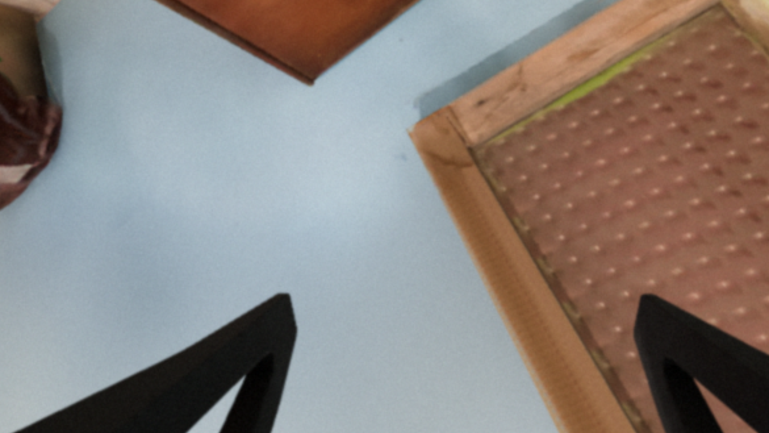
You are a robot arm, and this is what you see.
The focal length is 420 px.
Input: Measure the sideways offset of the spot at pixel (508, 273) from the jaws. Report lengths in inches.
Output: right by 3.1
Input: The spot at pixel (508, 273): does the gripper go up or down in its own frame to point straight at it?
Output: down
